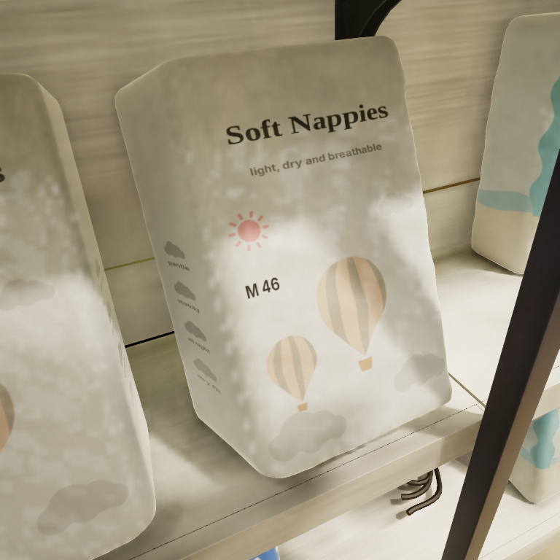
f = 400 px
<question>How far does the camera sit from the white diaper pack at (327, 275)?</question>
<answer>Depth: 342 mm.</answer>
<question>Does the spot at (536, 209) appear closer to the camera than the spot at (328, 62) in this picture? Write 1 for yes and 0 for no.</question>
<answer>0</answer>
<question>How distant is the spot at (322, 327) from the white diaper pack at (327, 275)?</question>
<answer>About 44 mm, straight-line.</answer>
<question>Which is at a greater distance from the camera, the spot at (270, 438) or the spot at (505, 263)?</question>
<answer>The spot at (505, 263) is further away.</answer>
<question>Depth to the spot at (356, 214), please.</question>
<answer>I'd estimate 347 mm.</answer>
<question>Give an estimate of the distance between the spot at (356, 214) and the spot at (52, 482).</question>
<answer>About 308 mm apart.</answer>
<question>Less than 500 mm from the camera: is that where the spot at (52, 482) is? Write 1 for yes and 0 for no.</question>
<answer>1</answer>
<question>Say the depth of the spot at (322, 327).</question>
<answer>Depth: 342 mm.</answer>
